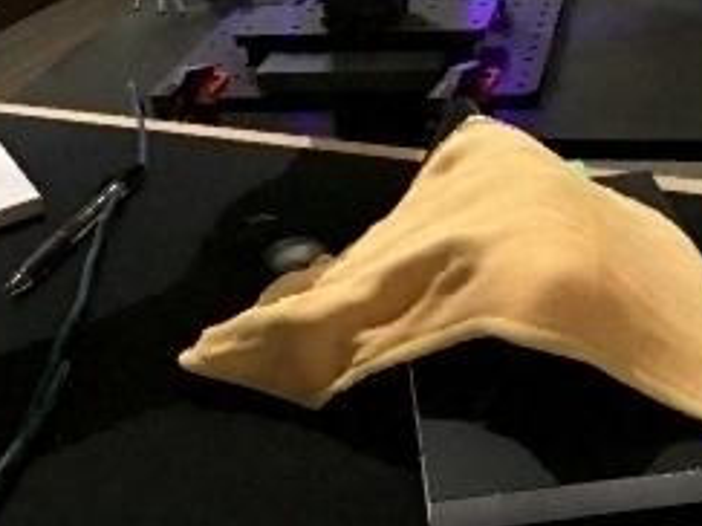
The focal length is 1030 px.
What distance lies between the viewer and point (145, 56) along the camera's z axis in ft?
3.063

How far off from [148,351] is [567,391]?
0.654 feet

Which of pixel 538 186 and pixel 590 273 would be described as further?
pixel 538 186

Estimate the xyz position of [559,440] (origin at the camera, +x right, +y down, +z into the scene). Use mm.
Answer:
(75, 64, 368)

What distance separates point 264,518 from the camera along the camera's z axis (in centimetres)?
37.8

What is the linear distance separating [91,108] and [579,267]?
0.578m

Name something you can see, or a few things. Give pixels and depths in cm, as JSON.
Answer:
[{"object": "yellow-orange cloth", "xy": [478, 226], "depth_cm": 39.8}, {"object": "book", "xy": [535, 466], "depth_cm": 35.8}]

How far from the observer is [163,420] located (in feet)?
1.427

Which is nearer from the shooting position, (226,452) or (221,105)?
(226,452)

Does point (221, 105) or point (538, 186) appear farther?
point (221, 105)

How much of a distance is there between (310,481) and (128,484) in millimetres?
73

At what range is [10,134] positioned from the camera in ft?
2.382

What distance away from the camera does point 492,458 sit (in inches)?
14.34

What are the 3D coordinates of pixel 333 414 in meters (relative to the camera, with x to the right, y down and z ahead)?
(-0.007, 0.063, 0.424)

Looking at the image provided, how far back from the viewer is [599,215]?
41.9 cm

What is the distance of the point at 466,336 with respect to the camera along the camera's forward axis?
0.378 meters

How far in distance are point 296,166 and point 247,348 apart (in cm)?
22.1

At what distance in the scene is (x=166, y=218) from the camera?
0.591 meters
